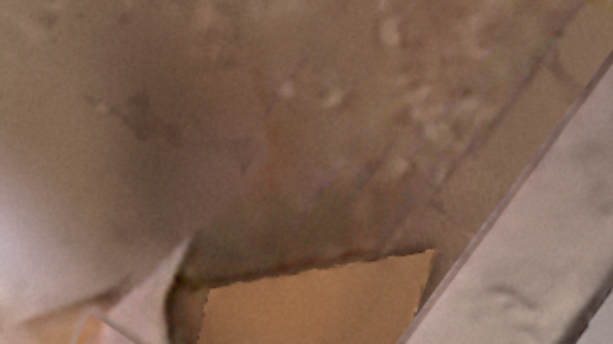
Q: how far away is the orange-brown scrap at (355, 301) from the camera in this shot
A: 121 cm
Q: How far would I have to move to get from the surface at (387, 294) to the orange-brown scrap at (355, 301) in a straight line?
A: 2 cm
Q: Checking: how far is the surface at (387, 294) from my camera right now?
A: 121 cm
